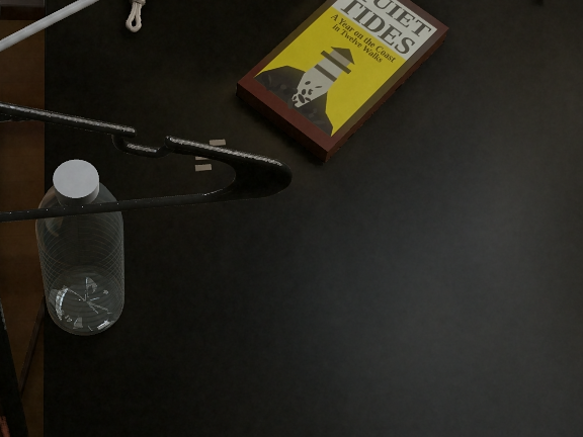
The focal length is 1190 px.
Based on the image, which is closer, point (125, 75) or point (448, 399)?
point (448, 399)

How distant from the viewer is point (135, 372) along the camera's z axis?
3.074 feet

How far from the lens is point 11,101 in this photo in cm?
158.3

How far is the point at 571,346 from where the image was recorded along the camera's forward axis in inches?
39.04

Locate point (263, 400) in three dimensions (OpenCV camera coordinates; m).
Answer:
(-0.022, 0.143, 0.938)

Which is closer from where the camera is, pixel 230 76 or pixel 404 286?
pixel 404 286

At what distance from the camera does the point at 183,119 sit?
3.471 feet

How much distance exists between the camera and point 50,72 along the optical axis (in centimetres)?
106.6

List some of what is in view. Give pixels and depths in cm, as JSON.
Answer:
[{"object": "black hanger", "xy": [250, 182], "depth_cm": 78.7}, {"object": "yellow book", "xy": [381, 51], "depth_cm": 109.6}]

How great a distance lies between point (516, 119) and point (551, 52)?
0.093 meters

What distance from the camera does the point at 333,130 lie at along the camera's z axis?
104.6 centimetres

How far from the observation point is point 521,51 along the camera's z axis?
114.2 cm

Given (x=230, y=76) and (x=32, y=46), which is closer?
(x=230, y=76)

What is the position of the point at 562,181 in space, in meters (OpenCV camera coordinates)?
(0.246, -0.034, 1.073)

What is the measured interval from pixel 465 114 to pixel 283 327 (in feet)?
0.915

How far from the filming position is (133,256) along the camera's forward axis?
3.236ft

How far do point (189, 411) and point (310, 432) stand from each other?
9.5cm

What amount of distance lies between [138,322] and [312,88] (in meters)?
0.268
